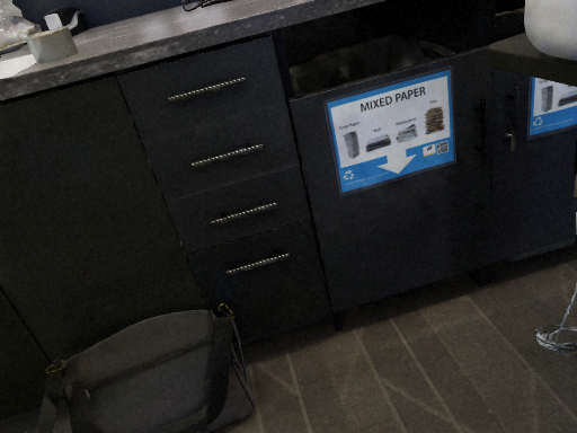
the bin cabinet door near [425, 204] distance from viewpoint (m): 1.173
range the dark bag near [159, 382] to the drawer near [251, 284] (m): 0.308
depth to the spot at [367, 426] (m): 1.067
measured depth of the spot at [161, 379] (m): 1.069
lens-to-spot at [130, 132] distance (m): 0.946
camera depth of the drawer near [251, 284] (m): 1.182
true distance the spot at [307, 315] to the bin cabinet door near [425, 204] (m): 0.421
